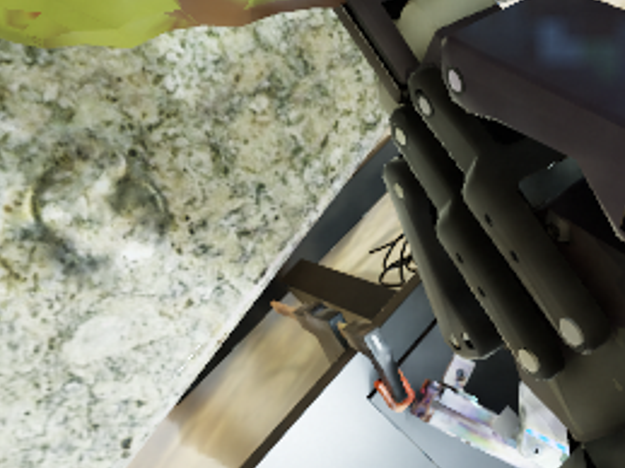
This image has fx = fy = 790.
Measured from the camera, the closer of point (346, 220) and point (614, 297) is point (614, 297).
Weighing point (298, 119) against point (244, 319) for camera distance, the nearer is point (298, 119).
Between point (370, 264) and point (95, 124), the one closer to the camera is point (95, 124).
Point (556, 300) is at a depth of 0.144 m.
Measured in 3D, the distance from point (614, 297) to point (346, 220) is 1.408 m.
